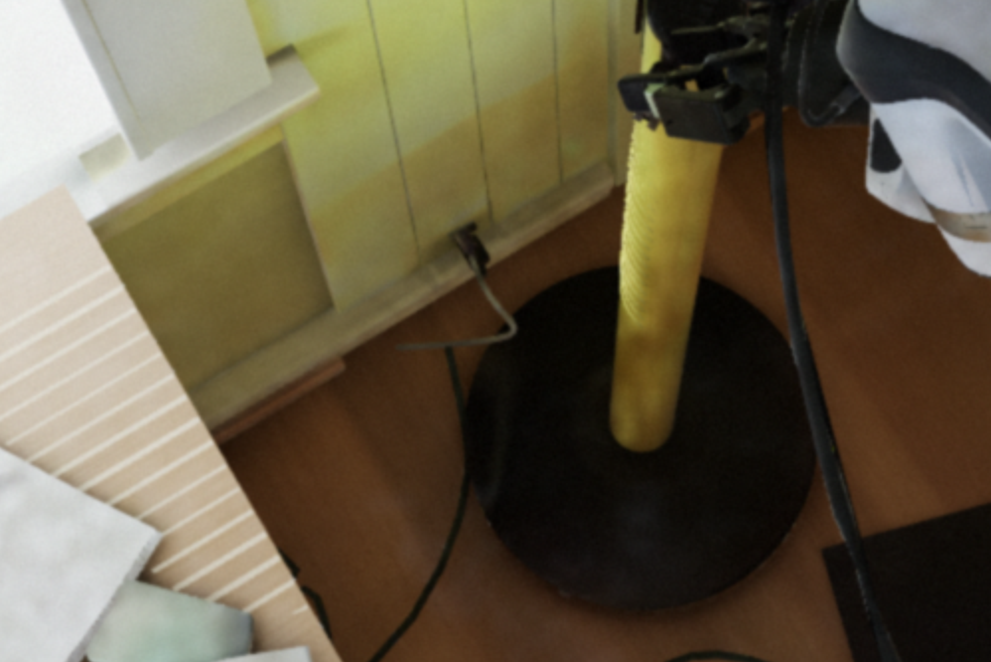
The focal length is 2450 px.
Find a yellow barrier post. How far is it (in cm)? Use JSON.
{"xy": [668, 376], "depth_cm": 216.2}
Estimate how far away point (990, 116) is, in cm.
106.0
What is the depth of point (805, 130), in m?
2.588
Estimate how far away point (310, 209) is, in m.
2.172
